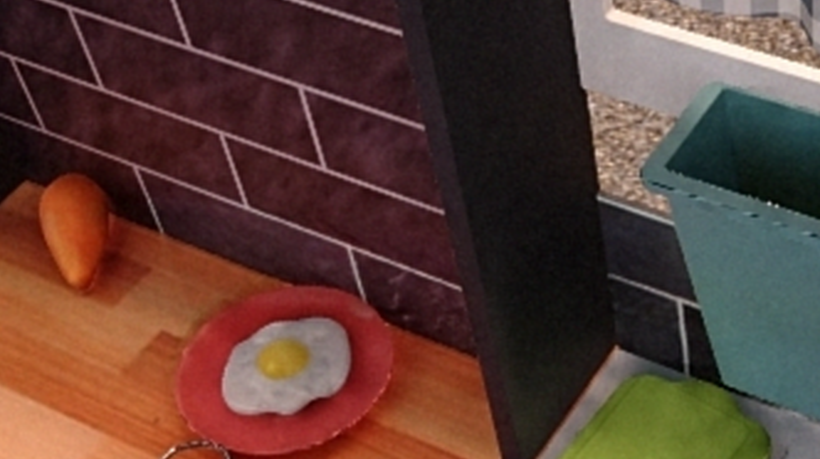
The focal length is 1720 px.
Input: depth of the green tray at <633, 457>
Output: 706 millimeters
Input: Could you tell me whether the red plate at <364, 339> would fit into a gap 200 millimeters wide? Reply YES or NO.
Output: YES
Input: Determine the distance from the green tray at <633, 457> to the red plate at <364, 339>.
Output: 140 millimeters
